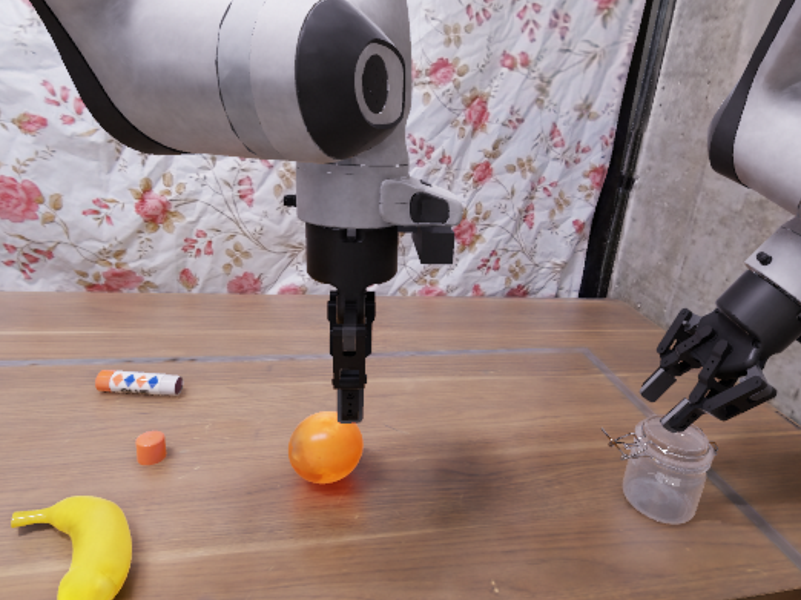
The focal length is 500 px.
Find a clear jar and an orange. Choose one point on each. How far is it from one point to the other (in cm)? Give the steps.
Clear jar: at (674, 465), depth: about 51.1 cm
Orange: at (329, 453), depth: about 50.5 cm
Offset in the image plane: about 35.0 cm
Depth offset = 51.1 - 50.5 = 0.6 cm
Straight-line distance = sqrt(offset in the image plane^2 + depth offset^2) = sqrt(35.0^2 + 0.6^2) = 35.0 cm
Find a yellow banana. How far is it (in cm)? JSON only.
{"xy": [106, 533], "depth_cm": 41.1}
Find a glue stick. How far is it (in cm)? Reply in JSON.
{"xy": [128, 385], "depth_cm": 63.9}
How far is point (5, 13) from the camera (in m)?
0.736
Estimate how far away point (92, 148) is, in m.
0.823
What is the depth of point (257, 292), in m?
1.015
